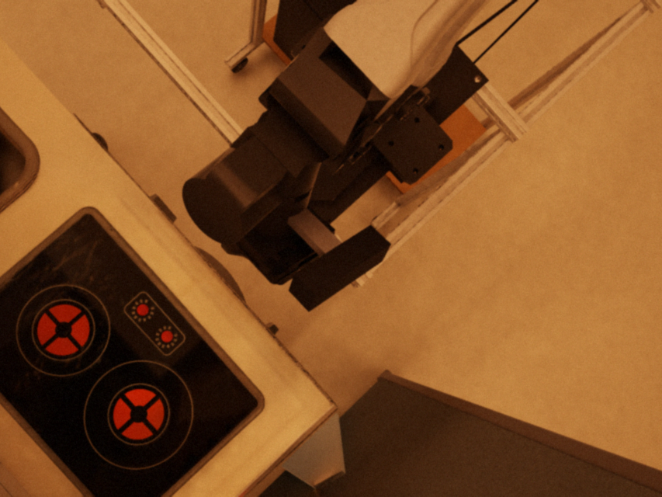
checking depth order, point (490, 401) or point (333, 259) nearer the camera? Point (333, 259)
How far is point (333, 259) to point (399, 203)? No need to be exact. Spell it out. Eighty-four centimetres
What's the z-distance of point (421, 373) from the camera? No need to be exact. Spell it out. One hundred forty-two centimetres
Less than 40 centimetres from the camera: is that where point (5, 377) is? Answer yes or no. No
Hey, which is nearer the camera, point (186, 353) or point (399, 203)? Point (186, 353)
